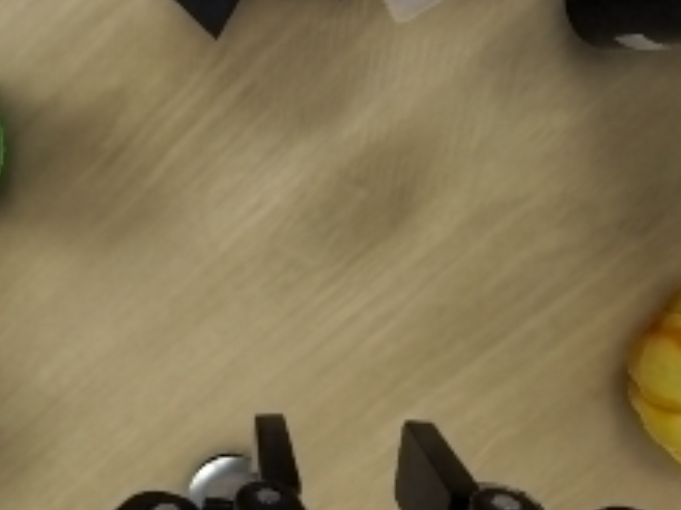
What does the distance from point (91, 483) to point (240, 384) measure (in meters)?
0.110

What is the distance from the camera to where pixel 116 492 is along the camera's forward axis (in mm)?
384

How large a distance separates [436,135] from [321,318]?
0.115 meters

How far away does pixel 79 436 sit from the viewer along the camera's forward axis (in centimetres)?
36.9

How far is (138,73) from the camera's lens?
13.48 inches

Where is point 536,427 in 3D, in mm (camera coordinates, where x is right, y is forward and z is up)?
(120, 459, -114)

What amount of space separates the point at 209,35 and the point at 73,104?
0.247 ft

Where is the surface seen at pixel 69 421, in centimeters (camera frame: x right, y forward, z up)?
(-15.7, 36.6, -9.6)

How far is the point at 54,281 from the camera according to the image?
34.8 cm

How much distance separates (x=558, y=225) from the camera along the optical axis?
43.0 centimetres

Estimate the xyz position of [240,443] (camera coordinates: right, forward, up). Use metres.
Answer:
(-0.062, 0.401, -0.115)

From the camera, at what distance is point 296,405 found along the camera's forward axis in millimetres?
406

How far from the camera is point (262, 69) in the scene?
361mm

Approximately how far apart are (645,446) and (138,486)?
1.094 ft

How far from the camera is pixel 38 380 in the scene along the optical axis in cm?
35.6

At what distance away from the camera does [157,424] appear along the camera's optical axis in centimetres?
38.2
